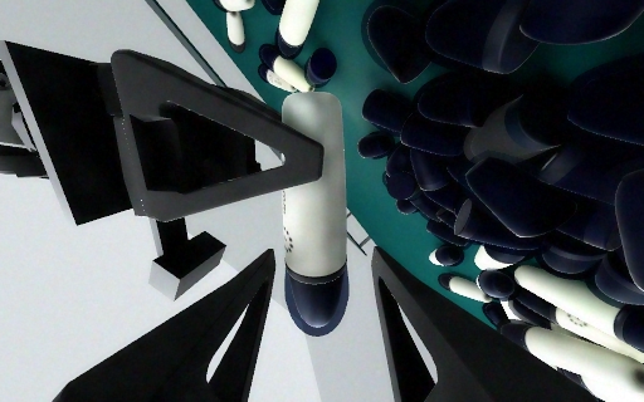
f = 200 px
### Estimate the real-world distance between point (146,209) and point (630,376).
37.3 centimetres.

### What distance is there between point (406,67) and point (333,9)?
13.2 centimetres.

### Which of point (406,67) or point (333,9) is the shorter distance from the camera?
Point (406,67).

